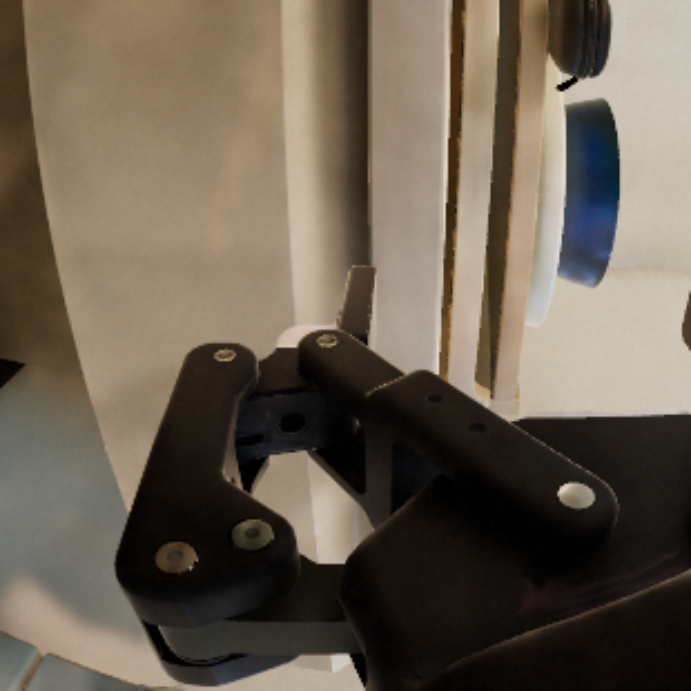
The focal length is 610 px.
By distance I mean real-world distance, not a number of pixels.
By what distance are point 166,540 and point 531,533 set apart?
4.6cm

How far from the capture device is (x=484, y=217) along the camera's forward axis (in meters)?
0.412

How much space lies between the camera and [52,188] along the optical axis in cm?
18.9

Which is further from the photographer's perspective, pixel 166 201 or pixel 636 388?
pixel 636 388

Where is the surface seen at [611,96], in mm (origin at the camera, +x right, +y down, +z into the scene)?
(436, -394, 861)

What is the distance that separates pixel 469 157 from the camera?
391 millimetres

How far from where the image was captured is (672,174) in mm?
907

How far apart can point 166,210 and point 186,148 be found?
0.074 feet

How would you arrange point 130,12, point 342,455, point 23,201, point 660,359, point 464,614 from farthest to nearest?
point 660,359 → point 23,201 → point 130,12 → point 342,455 → point 464,614

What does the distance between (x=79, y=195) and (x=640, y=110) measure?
947 millimetres

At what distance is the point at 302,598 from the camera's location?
0.076m

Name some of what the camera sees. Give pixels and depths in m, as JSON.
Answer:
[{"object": "black eyeglass case", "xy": [578, 5], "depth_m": 0.300}]

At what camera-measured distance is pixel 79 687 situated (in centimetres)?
27.9

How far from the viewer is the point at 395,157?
0.161 m

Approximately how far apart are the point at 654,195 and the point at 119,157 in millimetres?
987

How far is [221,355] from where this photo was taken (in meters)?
0.112

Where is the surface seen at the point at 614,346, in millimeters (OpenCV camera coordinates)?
(374, 12, 797)

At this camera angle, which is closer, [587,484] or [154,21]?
[587,484]
